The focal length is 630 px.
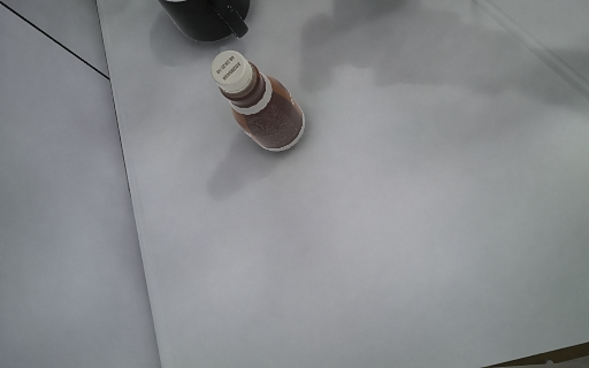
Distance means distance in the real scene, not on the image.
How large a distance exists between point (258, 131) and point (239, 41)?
0.526 feet

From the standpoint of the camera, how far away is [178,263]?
2.204 ft

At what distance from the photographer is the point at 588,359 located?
48.54 inches

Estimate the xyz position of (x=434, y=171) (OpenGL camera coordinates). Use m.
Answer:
(0.139, 0.012, -0.627)

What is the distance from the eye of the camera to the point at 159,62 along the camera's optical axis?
731 mm

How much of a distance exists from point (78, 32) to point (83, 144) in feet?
0.484

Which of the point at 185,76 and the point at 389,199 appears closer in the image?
the point at 389,199

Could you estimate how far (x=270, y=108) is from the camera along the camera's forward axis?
57.6 cm

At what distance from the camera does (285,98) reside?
59.3 cm

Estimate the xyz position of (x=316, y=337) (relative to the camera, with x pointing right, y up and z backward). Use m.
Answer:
(0.022, -0.151, -0.620)

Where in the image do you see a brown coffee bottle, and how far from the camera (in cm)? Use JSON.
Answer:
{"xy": [255, 108], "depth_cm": 56.5}

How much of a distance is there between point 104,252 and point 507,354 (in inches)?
15.43

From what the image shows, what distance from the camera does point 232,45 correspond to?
71.2 centimetres

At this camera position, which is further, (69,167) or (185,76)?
(185,76)

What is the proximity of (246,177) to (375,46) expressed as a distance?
196 mm

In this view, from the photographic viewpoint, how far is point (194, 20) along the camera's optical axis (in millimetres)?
667

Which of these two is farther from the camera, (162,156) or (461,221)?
(162,156)

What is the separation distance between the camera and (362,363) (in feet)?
1.982
